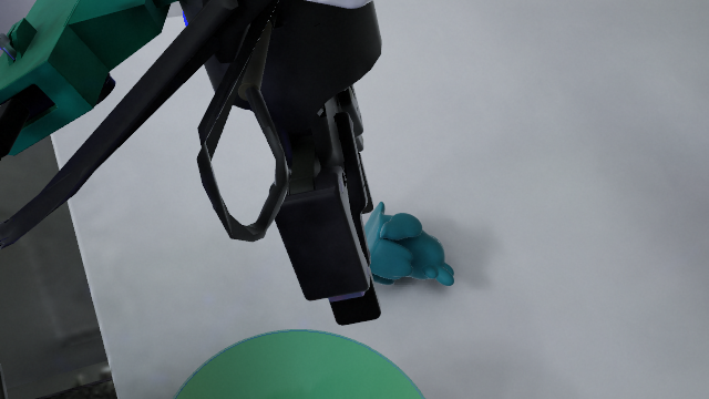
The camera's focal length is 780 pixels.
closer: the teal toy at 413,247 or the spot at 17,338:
The teal toy at 413,247
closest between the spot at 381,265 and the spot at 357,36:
The spot at 357,36
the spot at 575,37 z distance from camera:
31.8 inches
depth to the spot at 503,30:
31.4 inches
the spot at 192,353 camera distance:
20.1 inches
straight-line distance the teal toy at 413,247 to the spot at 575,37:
15.1 inches
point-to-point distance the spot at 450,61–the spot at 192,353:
15.4 inches
